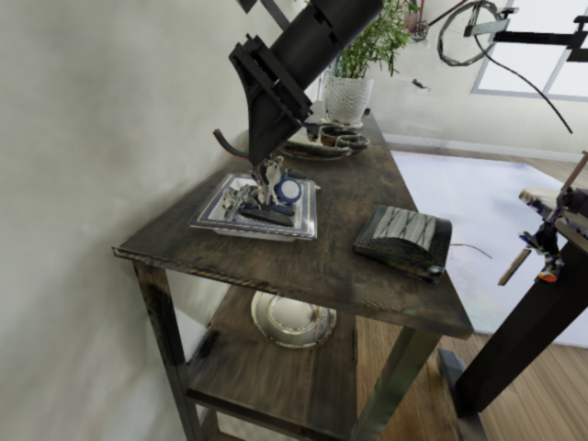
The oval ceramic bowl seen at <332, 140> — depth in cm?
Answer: 61
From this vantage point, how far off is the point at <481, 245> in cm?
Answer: 176
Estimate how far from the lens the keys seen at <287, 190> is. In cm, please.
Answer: 35
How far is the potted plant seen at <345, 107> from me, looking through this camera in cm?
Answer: 89
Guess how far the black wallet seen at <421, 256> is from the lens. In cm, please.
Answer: 27
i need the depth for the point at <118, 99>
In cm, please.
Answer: 24
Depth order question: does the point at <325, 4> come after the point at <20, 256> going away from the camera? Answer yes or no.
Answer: yes
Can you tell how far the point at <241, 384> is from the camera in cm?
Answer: 47
